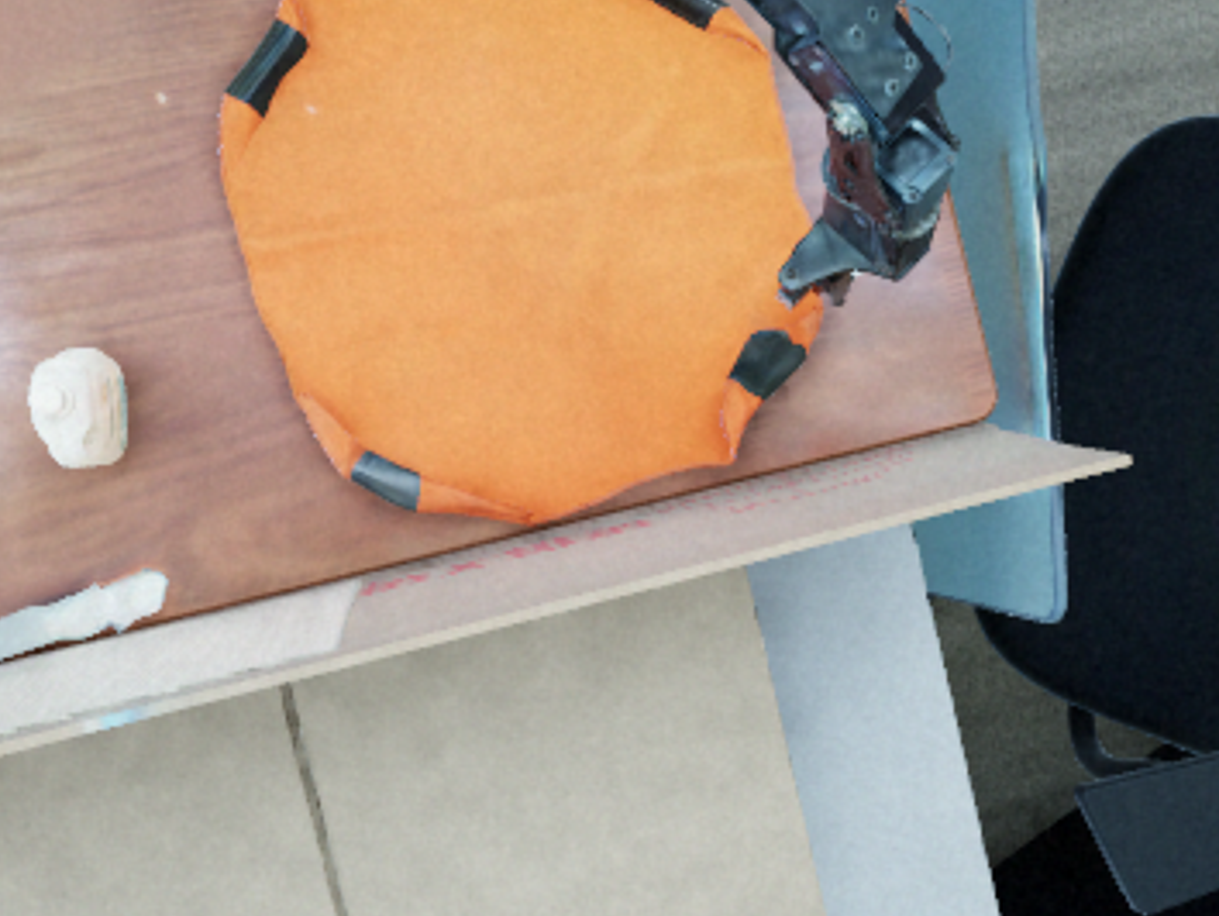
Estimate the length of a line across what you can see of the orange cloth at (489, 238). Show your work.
Actual size: about 30.5 cm
Edges: (255, 297), (795, 162)
Size in the image = sqrt((795 - 255)^2 + (297 - 162)^2) = 557 px
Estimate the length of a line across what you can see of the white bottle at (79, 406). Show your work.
Actual size: about 5.7 cm
Edges: (79, 347), (79, 464)
Size in the image = 464 - 347 = 117 px
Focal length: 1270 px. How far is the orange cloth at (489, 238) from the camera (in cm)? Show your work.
Depth = focal length * actual size / size in the image = 1270 * 30.5 / 557 = 69.5 cm
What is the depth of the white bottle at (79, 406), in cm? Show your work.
Depth = focal length * actual size / size in the image = 1270 * 5.7 / 117 = 61.9 cm
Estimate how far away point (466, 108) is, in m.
0.689
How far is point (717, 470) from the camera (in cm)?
72.2
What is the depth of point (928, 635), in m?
0.866
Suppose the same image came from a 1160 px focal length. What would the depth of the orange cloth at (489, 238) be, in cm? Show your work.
Depth = focal length * actual size / size in the image = 1160 * 30.5 / 557 = 63.5 cm
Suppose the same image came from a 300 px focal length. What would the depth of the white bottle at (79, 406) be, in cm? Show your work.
Depth = focal length * actual size / size in the image = 300 * 5.7 / 117 = 14.6 cm
